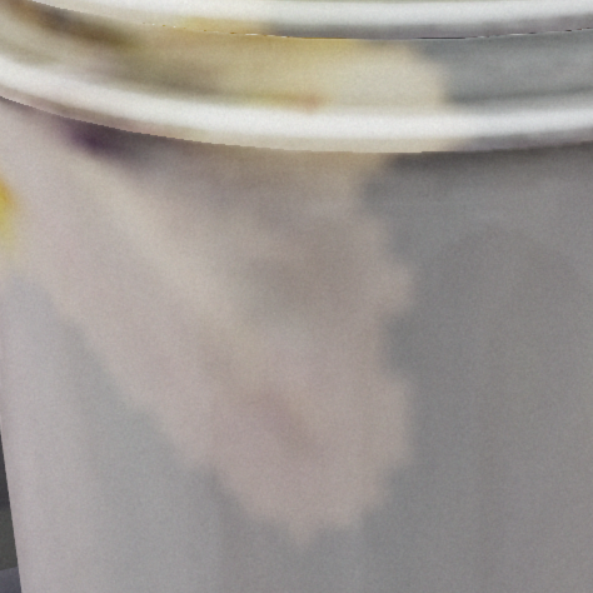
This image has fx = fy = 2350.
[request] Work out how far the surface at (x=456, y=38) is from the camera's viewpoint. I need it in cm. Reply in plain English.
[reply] The depth of the surface at (x=456, y=38) is 33.0 centimetres.
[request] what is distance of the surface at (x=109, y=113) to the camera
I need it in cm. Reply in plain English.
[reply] The camera's distance to the surface at (x=109, y=113) comes out to 34.6 centimetres.
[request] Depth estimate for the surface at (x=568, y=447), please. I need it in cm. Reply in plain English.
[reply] The camera's distance to the surface at (x=568, y=447) comes out to 36.6 centimetres.
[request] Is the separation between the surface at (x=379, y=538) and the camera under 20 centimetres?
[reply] No
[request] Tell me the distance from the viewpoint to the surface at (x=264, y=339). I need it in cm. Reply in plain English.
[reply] The estimated depth of the surface at (x=264, y=339) from the camera is 35.9 centimetres.
